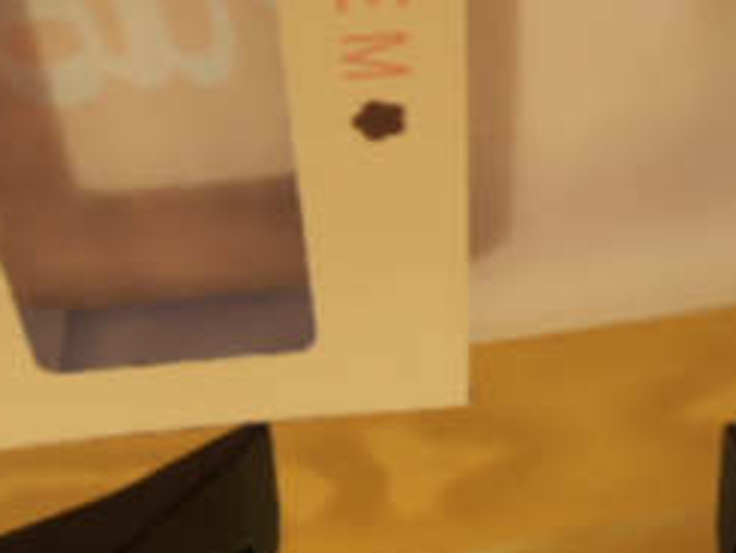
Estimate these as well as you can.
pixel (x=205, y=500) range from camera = 0.134 m.
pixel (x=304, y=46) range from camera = 0.208 m.
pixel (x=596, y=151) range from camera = 0.270 m.
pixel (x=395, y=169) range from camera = 0.225 m.
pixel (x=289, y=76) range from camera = 0.212 m.
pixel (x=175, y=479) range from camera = 0.135 m.
